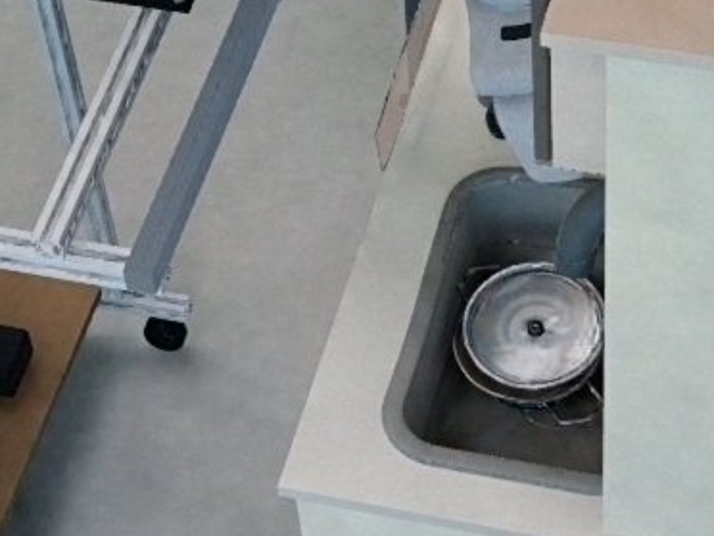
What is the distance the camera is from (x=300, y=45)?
2693 millimetres

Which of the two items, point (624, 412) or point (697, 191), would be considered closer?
point (697, 191)

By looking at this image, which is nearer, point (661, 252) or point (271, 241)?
point (661, 252)

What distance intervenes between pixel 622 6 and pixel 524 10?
368mm

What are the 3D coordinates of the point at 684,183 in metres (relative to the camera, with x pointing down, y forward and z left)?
(-0.041, 1.210, -0.161)

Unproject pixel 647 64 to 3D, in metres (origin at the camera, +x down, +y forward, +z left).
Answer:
(-0.095, 1.152, -0.136)

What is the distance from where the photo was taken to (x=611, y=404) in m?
1.37

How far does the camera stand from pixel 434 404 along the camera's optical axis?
5.300 ft

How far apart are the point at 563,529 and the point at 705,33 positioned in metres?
0.44

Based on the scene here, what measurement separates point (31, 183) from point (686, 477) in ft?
4.33

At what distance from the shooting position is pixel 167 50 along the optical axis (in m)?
2.70

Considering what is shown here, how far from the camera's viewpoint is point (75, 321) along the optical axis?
7.747 ft

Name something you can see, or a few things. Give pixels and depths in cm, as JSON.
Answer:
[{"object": "cupboard door", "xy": [540, 8], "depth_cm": 115.8}, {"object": "silver pot lid", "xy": [521, 316], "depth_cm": 162.3}]

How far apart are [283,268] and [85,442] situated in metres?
0.28

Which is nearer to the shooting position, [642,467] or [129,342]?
[642,467]

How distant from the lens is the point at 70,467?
2.36 m

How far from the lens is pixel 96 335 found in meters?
2.46

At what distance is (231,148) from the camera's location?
2.60 m
